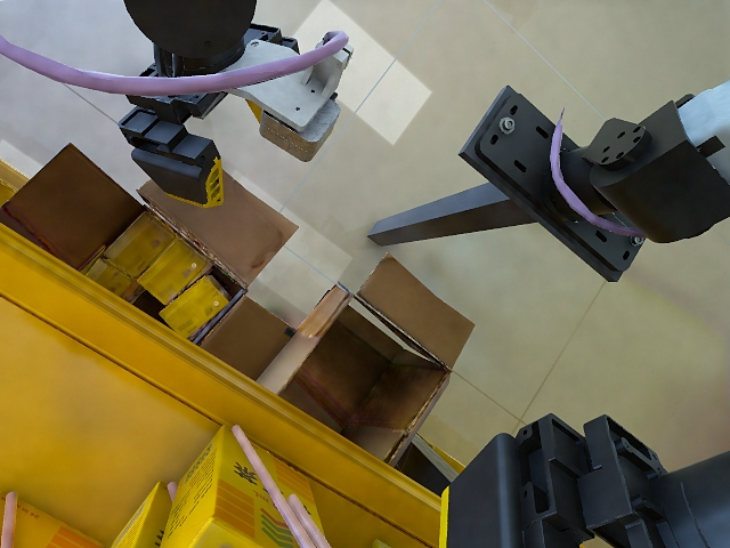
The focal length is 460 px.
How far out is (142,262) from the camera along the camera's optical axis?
488mm

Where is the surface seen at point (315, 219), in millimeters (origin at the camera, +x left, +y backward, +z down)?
(112, -1031, -122)

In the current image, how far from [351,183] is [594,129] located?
2.266 ft

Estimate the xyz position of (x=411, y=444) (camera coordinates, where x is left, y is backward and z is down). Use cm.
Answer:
(-6.0, -59.2, 22.1)

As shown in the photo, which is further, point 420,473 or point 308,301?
point 308,301

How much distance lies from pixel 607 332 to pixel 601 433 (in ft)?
3.97

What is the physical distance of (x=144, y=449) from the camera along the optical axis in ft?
0.84

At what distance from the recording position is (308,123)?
294 millimetres

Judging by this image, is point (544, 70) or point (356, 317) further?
point (544, 70)

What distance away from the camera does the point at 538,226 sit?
1181mm

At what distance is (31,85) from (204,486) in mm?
1005

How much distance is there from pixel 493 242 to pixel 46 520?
1.05 meters

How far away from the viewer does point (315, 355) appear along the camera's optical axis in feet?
2.11

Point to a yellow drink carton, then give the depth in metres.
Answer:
[197,317], 0.503 metres

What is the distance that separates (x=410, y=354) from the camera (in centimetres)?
63.9

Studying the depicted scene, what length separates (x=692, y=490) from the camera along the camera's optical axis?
6.28 inches

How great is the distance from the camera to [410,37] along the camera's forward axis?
108.4 centimetres

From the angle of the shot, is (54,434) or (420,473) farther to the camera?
(420,473)

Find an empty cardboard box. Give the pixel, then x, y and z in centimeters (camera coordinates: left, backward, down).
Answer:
(370, 377), at (-0.7, -66.3, 15.0)
